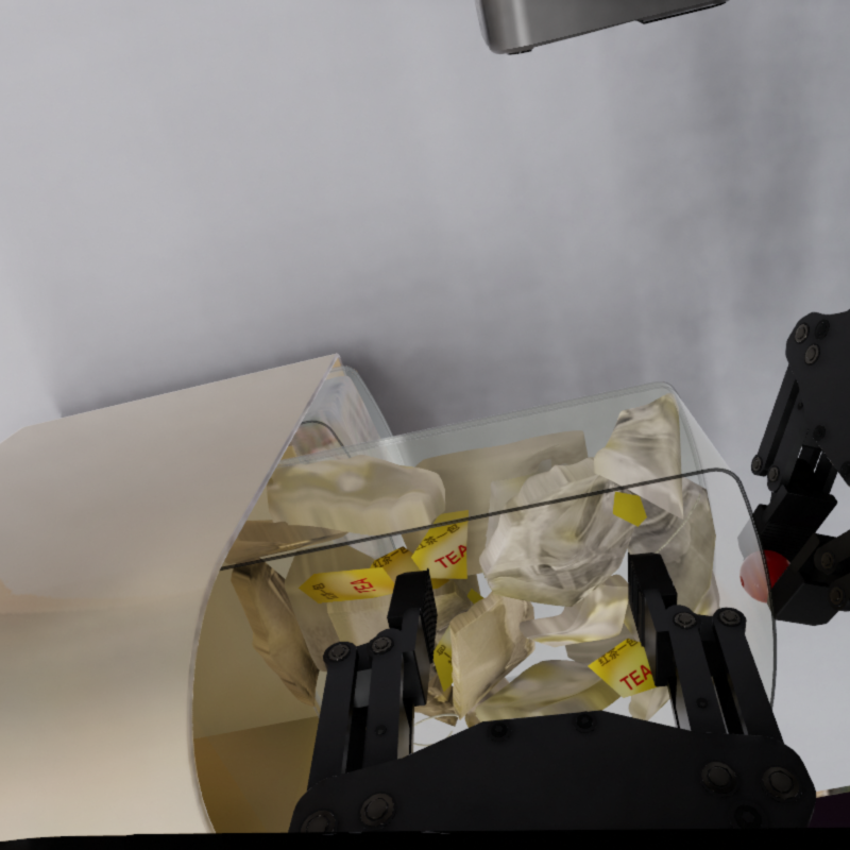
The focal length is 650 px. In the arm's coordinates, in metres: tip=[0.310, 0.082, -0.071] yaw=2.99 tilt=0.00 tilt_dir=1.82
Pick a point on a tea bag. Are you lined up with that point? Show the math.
Tea bag: pixel (495, 625)
Going straight down, the gripper lands at: (528, 558)
Error right in the image ≈ -0.013 m
Error up in the image ≈ -0.039 m
Image right, in the arm's axes = (cos(yaw), sin(yaw)) = (cos(2.99), sin(2.99)) = (-0.989, 0.151)
Image up, in the arm's axes = (-sin(yaw), cos(yaw)) = (-0.151, -0.989)
Move = error right · image right + error up · image up = -0.013 · (-0.989, 0.151) + (-0.039) · (-0.151, -0.989) = (0.019, 0.037) m
Goal = tip + move = (0.310, 0.082) + (0.019, 0.037) = (0.329, 0.119) m
Length of the move = √(0.019² + 0.037²) = 0.042 m
Lined up (within 0.02 m)? 0.042 ≥ 0.02, so no
